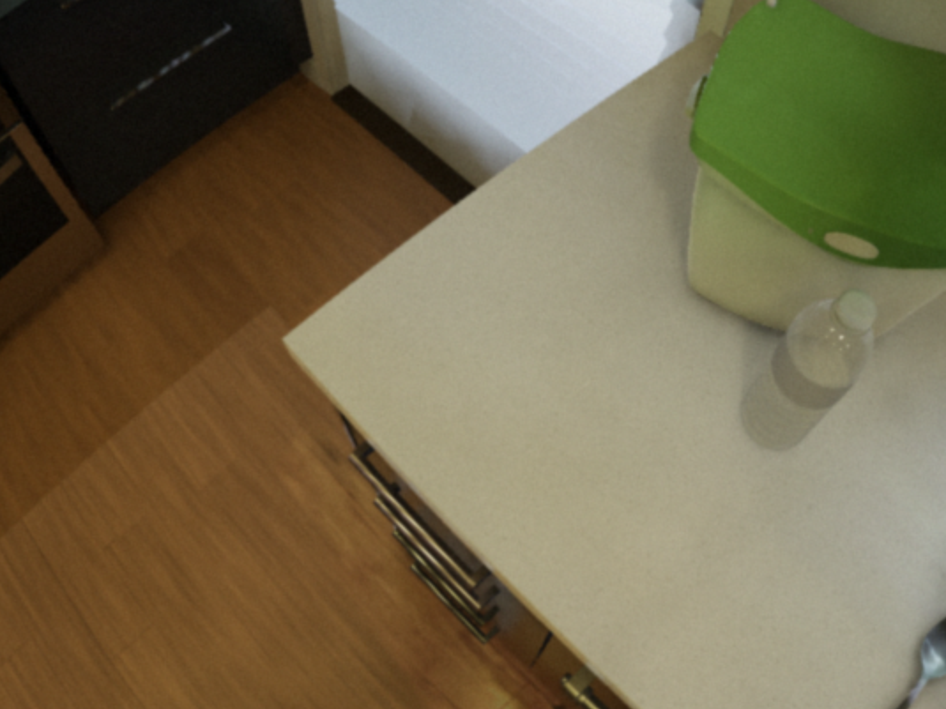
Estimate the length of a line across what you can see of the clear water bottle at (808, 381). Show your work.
Physical size ≈ 6.1 cm
Opposite edges: (773, 354), (837, 403)
Apparent size = sqrt((837 - 773)^2 + (403 - 354)^2) = 81 px
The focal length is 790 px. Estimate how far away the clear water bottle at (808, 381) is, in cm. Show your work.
Depth = focal length * physical size / apparent size = 790 * 6.1 / 81 = 59.5 cm
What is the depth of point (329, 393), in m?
0.672
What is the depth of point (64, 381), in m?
1.619
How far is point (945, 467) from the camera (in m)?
0.669
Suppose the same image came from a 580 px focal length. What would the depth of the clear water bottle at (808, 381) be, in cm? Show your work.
Depth = focal length * physical size / apparent size = 580 * 6.1 / 81 = 43.7 cm
